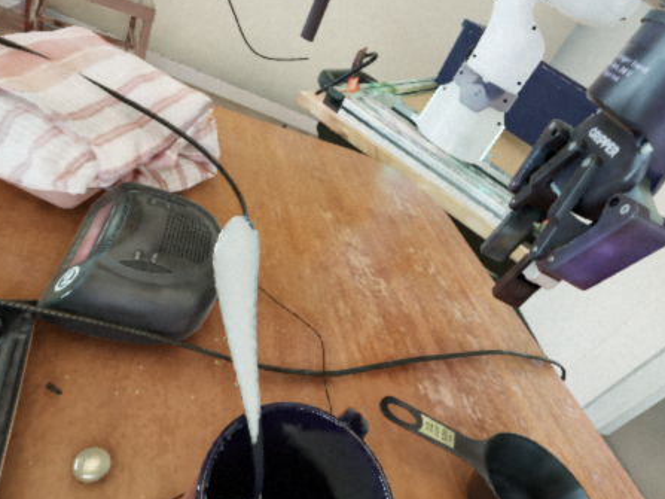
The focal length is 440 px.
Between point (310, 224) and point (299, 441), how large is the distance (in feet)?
1.05

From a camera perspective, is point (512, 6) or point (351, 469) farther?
point (512, 6)

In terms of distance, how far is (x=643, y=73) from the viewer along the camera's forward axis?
21.9 centimetres

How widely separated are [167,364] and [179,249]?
78 millimetres

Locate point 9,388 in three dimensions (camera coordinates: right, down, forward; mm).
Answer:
(-161, 69, 222)

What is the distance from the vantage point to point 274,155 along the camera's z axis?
0.60m

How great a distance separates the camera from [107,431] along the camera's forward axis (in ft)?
0.82

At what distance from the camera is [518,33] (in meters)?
0.73

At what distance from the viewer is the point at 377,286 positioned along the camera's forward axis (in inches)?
18.64

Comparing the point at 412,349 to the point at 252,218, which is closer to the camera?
the point at 412,349

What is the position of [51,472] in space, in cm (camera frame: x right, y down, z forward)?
(-14.1, 11.2, 22.4)

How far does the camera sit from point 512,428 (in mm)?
399

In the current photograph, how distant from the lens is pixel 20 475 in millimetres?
218

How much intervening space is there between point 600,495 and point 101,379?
413 millimetres

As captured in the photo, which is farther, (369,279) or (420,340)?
(369,279)

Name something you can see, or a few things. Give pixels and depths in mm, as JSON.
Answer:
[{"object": "black clock radio", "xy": [156, 231], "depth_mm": 311}, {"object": "small shiny ball", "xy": [88, 466], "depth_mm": 226}, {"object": "striped cloth", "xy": [46, 105], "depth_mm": 331}, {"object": "metal utensil", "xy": [241, 306], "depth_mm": 172}, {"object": "black measuring cup", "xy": [506, 487], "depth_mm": 341}]

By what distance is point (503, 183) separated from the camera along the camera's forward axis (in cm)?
99.3

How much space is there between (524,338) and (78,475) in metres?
0.47
